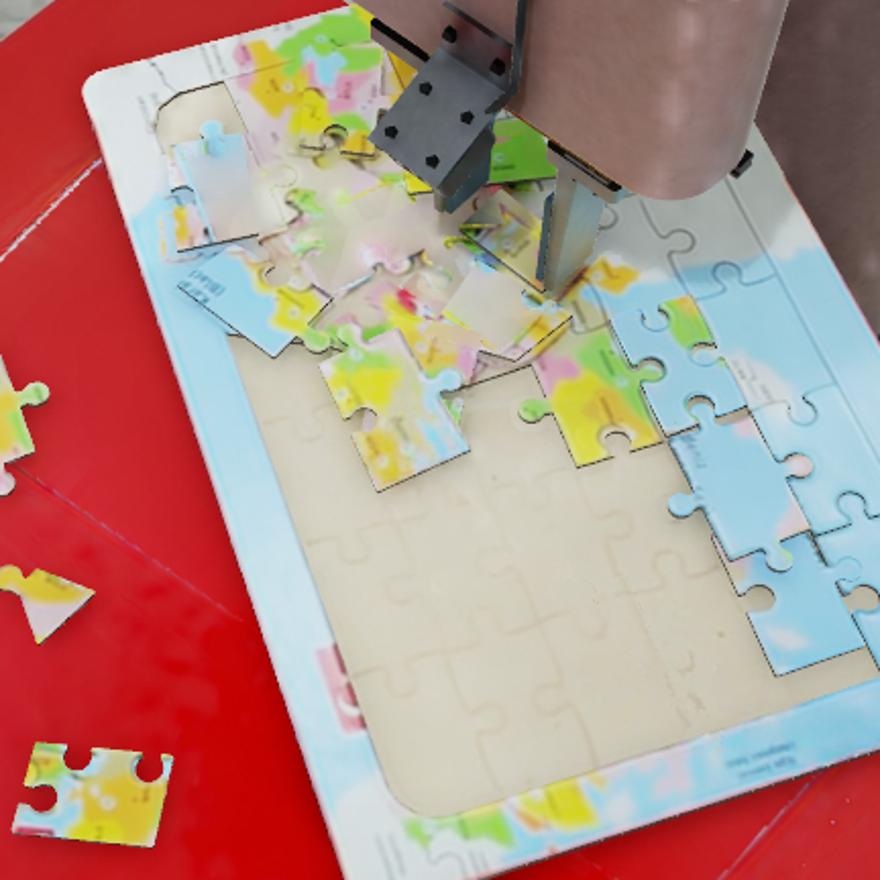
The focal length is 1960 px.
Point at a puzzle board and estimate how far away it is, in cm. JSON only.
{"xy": [514, 610], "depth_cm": 59.5}
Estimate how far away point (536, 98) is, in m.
0.555
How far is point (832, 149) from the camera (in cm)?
87.4
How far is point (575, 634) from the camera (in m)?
0.591
